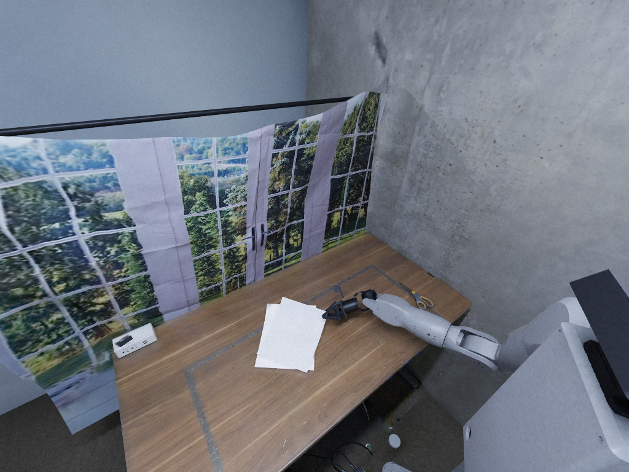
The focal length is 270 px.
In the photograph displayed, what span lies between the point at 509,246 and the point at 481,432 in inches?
32.96

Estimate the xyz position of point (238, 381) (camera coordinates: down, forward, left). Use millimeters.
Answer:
(541, 994, 284)

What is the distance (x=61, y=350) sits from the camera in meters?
0.952

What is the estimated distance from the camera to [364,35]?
4.517ft

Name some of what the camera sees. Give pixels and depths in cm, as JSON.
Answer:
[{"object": "white paper", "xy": [267, 327], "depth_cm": 118.4}, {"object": "white small box", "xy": [128, 342], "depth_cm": 105.1}]

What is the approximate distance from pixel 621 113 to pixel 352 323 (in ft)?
3.737

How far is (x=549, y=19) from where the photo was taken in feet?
2.769

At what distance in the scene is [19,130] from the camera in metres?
0.685

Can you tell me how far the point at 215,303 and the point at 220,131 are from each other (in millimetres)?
1051

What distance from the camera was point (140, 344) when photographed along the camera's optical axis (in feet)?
3.514

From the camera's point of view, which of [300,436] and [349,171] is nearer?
[300,436]

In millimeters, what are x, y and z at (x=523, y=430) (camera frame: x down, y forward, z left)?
(313, 432, -336)

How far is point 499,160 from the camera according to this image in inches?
42.23

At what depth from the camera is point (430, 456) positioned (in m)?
1.538

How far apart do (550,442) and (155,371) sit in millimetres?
1149

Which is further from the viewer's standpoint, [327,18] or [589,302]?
[327,18]

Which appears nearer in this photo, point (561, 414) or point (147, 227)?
point (561, 414)

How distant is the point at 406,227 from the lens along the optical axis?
154.5cm
